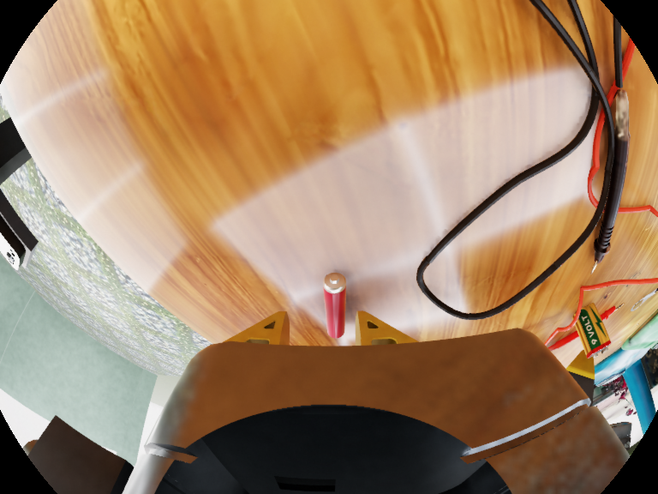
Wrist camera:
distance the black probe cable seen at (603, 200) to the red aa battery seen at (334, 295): 13.2 cm
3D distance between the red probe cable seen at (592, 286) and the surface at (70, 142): 32.2 cm
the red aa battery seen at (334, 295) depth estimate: 11.0 cm
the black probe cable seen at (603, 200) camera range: 6.0 cm
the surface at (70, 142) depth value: 6.5 cm
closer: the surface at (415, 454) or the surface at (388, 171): the surface at (415, 454)
